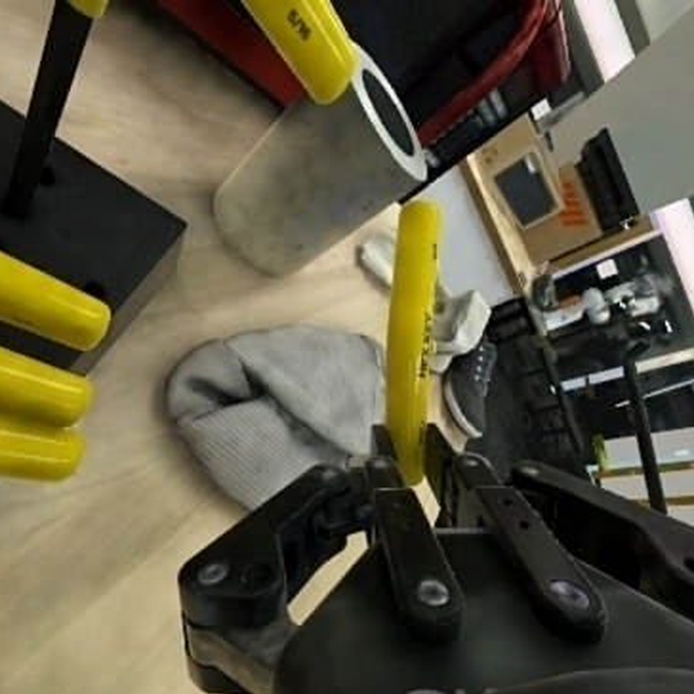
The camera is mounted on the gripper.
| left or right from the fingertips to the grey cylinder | left |
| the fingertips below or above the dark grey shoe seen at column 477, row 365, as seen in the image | below |
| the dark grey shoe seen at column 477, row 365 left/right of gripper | right |
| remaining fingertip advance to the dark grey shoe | 349 millimetres |
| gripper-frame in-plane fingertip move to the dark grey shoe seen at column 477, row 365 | 177 millimetres to the right / 39 millimetres down |
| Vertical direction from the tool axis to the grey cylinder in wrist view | up |
